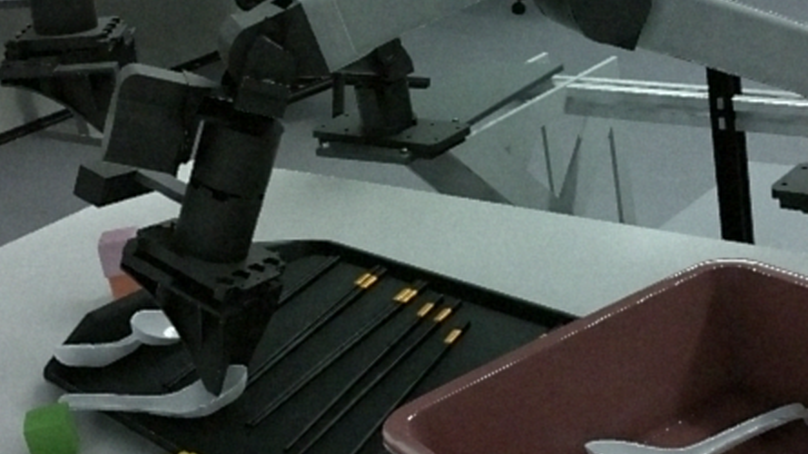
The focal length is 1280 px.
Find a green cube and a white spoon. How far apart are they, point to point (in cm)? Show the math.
Green cube: pixel (59, 433), depth ≈ 92.8 cm
White spoon: pixel (204, 402), depth ≈ 97.2 cm
Difference in the image plane ≈ 9.8 cm
Depth difference = 97.2 - 92.8 = 4.4 cm
Total distance = √(difference in the image plane² + depth difference²) = √(9.8² + 4.4²) = 10.7 cm
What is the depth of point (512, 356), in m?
0.797
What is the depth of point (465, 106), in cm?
155.2
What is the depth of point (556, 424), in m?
0.805
